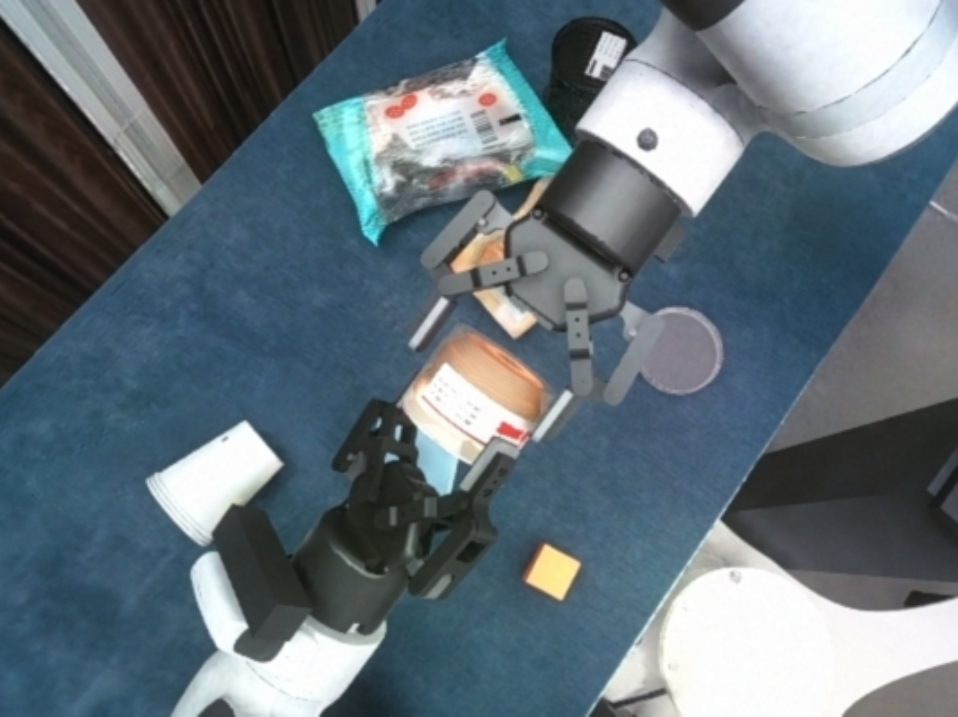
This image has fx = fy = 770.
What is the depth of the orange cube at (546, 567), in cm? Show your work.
Real size ≈ 3.8 cm
Edge pixels: (532, 560), (571, 581)
Apparent size = √((571 − 532)² + (581 − 560)²) = 44 px
Depth = focal length × real size ÷ apparent size = 770 × 3.8 ÷ 44 = 66.5 cm
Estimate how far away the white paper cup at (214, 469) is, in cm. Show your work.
Real size ≈ 5.9 cm
Edge pixels: (196, 451), (247, 501)
Apparent size = √((247 − 196)² + (501 − 451)²) = 71 px
Depth = focal length × real size ÷ apparent size = 770 × 5.9 ÷ 71 = 64.0 cm
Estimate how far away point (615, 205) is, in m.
0.420
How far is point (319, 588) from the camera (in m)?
0.477
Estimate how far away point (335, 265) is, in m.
0.743
